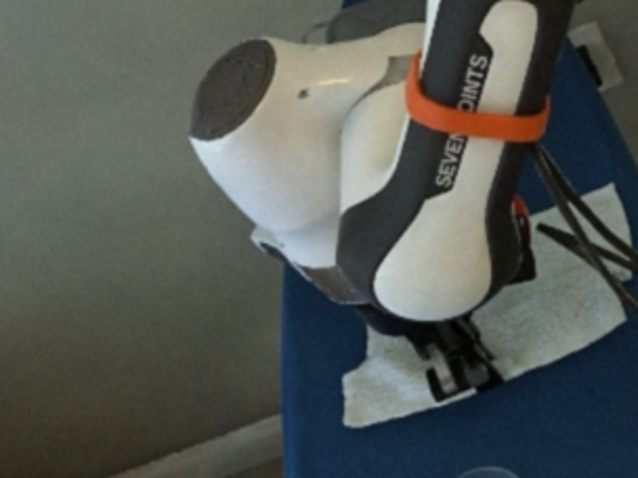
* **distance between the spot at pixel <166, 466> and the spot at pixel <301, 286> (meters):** 1.2
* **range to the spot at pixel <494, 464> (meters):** 1.1
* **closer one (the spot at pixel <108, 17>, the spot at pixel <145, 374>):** spot at pixel <108, 17>
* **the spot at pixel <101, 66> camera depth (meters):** 1.7
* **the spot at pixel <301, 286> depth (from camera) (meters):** 1.3
